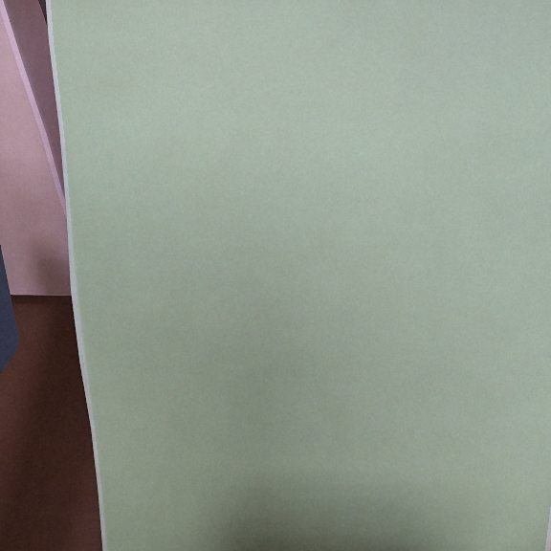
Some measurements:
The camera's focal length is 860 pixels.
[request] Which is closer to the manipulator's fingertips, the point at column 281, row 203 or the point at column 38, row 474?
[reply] point at column 281, row 203
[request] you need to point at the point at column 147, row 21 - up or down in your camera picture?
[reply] up
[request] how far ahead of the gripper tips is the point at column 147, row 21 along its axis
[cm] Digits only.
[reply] 0.9
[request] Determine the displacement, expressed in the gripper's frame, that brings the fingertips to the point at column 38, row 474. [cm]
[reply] left 4.0, down 3.7, forward 1.3
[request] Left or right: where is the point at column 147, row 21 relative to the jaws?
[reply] left
